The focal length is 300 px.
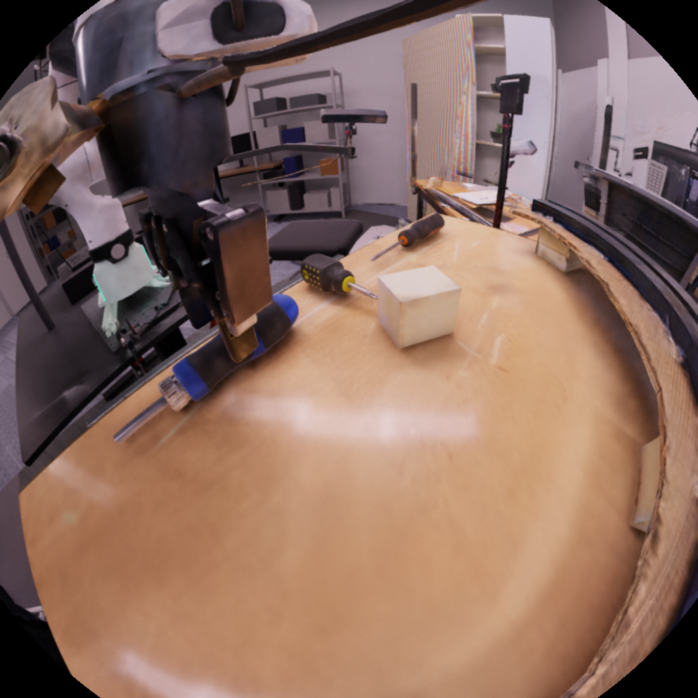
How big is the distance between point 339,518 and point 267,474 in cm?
5.0

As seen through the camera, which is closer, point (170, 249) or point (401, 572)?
point (401, 572)

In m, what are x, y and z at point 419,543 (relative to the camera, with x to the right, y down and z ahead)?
(0.035, 0.097, 0.122)

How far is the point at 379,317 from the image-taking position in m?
0.25

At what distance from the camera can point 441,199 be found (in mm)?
1149

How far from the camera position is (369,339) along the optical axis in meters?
0.24

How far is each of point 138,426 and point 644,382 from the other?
42.1cm

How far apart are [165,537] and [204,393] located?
104 millimetres

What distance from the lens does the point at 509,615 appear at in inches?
3.34

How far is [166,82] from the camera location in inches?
2.97

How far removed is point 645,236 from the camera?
1.182ft

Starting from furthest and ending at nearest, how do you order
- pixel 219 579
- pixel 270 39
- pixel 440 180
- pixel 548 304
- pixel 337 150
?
pixel 440 180 > pixel 337 150 > pixel 548 304 > pixel 219 579 > pixel 270 39

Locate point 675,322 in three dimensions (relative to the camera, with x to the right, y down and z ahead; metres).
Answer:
(0.257, -0.021, 0.128)

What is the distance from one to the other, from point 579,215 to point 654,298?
0.20 metres

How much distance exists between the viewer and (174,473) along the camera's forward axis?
0.16 metres

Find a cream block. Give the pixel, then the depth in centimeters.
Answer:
(422,309), 21.0 centimeters

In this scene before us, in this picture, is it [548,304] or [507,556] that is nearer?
[507,556]

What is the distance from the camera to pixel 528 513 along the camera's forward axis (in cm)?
12.4
